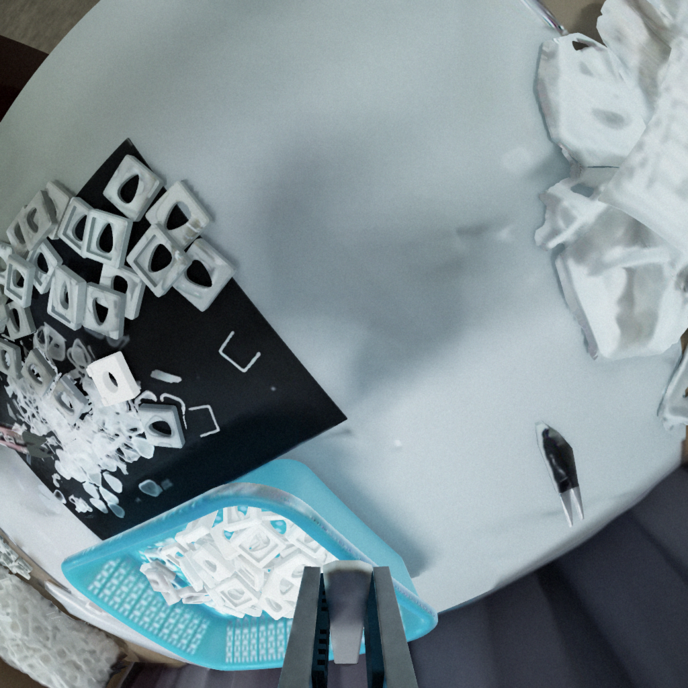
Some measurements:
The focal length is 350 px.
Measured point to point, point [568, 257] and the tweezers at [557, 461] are 153 millimeters apart.
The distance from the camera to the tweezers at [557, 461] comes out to 223 millimeters.
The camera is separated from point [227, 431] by 211 millimeters.
